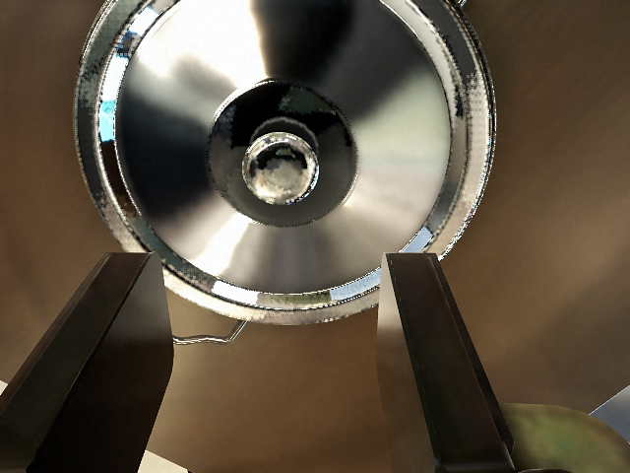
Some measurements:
[request] fingers -> the silver pot at (466, 21): lateral, vertical, depth? I need it in cm. A rough figure will do. Number only. Use signs: + is left and down and forward.
[reply] (-4, -3, 5)
[request] What is the separation between the fingertips and the spot at pixel (539, 43)? I need it in cm. A rough figure will do. Number only.
[reply] 11
[request] Could you work out how far sideways the hand has to go to line up with the spot at pixel (238, 49)? I need it in cm. A rough figure will do. Number only. Use signs: + is left.
[reply] 1
[request] How far are the tips of the gripper jaws from the spot at pixel (316, 17)? I need it in cm. A rough figure will do. Number only.
[reply] 7
[request] Does the TCP fall short of the spot at pixel (238, 49) after 4 cm along its heading? (Y/N)
[reply] Y
